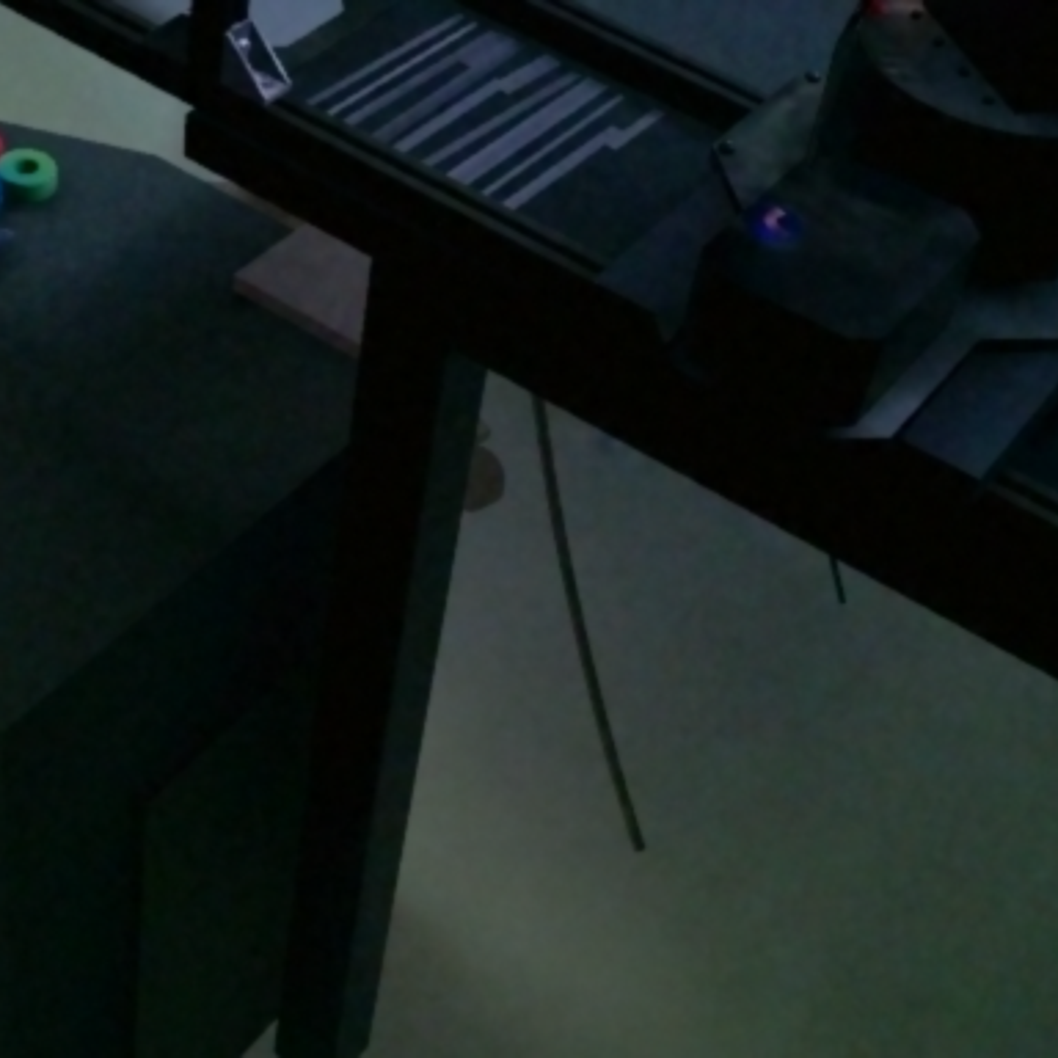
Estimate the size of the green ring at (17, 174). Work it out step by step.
Real span: about 3.4 cm
Edge pixels: (0, 176), (57, 176)
Span in pixels = 57 - 0 = 57 px
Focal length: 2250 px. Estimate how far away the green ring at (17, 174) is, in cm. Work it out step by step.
Distance from the camera = focal length * real span / span in pixels = 2250 * 3.4 / 57 = 134.2 cm
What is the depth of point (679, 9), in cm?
119.2
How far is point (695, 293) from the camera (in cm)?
89.9
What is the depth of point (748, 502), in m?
1.048
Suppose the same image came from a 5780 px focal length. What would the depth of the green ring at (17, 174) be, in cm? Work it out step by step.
Distance from the camera = focal length * real span / span in pixels = 5780 * 3.4 / 57 = 344.8 cm
